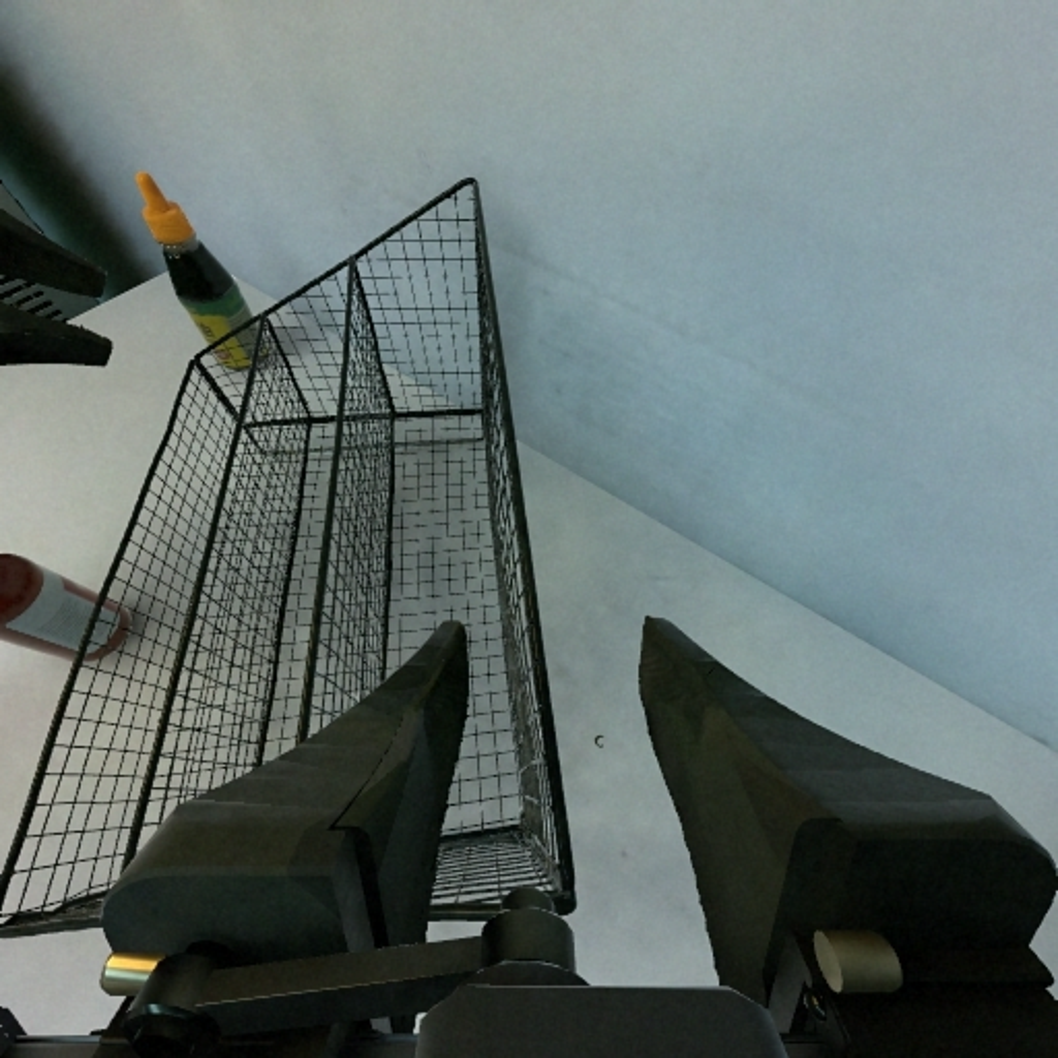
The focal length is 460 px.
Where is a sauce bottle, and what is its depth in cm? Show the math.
Location: (197, 277)
Edge pixels: (178, 297), (225, 267)
Apparent span = √((225 − 178)² + (297 − 267)²) = 56 px
Physical span ≈ 5.2 cm
Distance from the camera = focal length × physical span ÷ apparent span = 460 × 5.2 ÷ 56 = 42.7 cm
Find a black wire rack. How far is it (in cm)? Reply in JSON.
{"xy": [11, 928], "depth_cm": 18.7}
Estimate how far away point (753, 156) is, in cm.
21.5
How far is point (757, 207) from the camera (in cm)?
22.8
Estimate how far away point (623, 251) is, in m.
0.282
